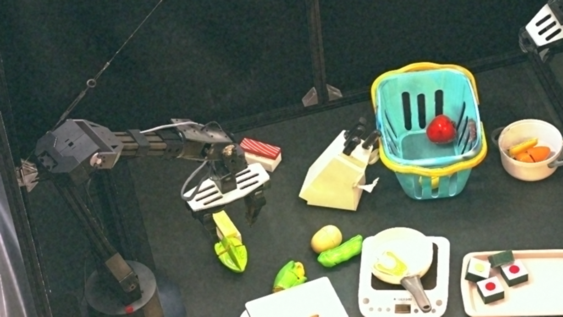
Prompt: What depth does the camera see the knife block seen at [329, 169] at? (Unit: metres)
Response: approx. 3.53m

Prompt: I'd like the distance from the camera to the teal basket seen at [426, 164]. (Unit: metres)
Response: approx. 3.49m

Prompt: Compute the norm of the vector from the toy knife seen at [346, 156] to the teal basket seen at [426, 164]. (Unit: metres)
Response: approx. 0.14m

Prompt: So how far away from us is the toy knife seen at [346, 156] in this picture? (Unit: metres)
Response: approx. 3.51m

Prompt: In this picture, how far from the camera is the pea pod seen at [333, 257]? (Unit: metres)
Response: approx. 3.48m

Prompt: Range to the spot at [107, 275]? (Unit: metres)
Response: approx. 3.33m

